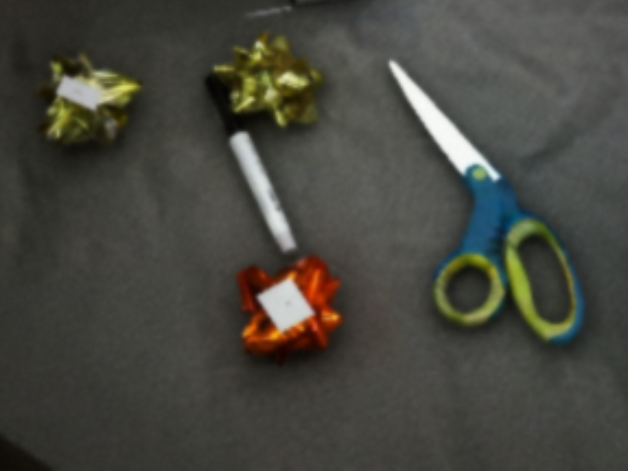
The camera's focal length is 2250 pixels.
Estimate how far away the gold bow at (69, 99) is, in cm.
135.5
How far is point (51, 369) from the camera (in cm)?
128.6
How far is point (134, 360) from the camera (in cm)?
128.7
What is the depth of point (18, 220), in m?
1.333
